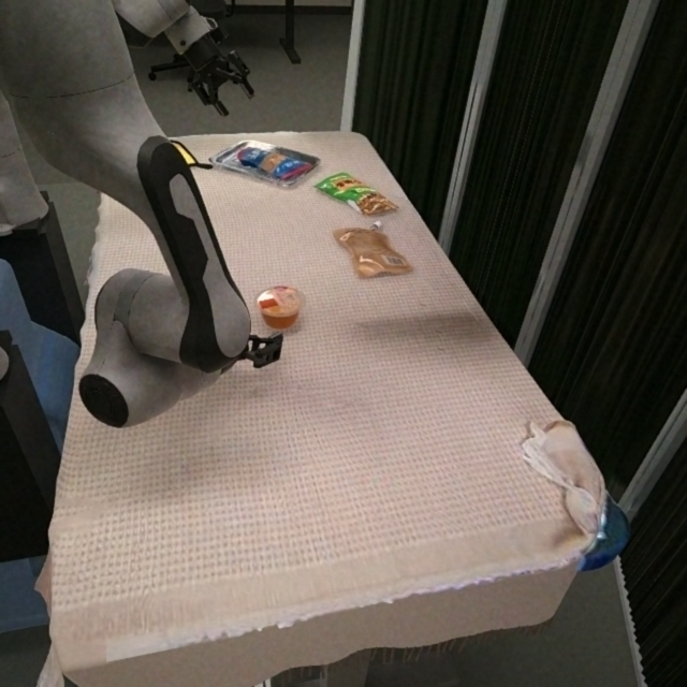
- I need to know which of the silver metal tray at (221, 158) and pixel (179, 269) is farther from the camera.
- The silver metal tray at (221, 158).
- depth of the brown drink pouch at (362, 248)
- 1.21 m.
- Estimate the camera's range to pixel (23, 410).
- 0.95 m.
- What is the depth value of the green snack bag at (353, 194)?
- 1.39 m.
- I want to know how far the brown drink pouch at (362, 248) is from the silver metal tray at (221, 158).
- 0.55 m.
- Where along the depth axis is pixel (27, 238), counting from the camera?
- 1.23 m.
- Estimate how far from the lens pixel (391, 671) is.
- 1.28 m.
